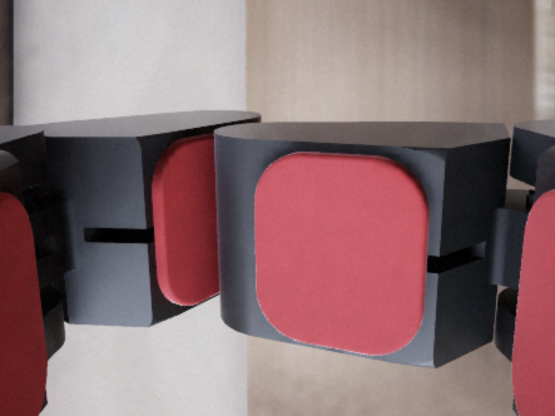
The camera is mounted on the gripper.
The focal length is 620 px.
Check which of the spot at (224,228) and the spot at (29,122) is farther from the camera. The spot at (29,122)
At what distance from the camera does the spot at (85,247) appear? Approx. 0.119 m
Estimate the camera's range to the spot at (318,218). Approx. 0.104 m
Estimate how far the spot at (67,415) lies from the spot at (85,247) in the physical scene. Approx. 0.179 m
